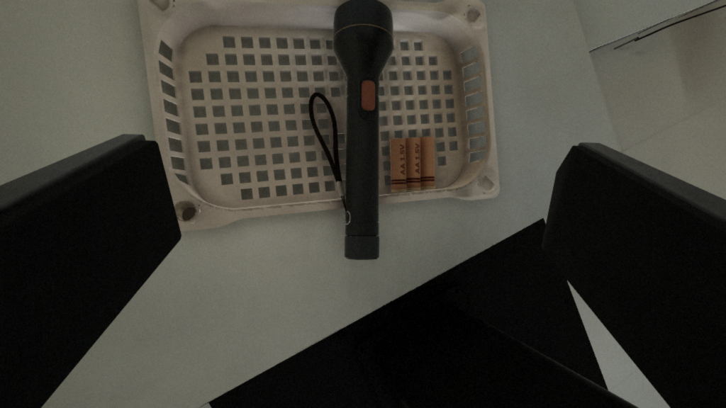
the orange battery @ (394, 149) z distance from camera (cm) = 32
the black cylinder @ (358, 248) z distance from camera (cm) = 26
depth at the spot at pixel (360, 113) (cm) = 27
depth reading for the white tray @ (195, 20) (cm) = 27
proximity winner the spot at pixel (320, 178) vs the black flashlight @ (366, 24) = black flashlight @ (366, 24)
which farther the spot at pixel (261, 150) or the spot at pixel (499, 258) = spot at pixel (499, 258)
the spot at pixel (329, 343) distance from lens (cm) = 47
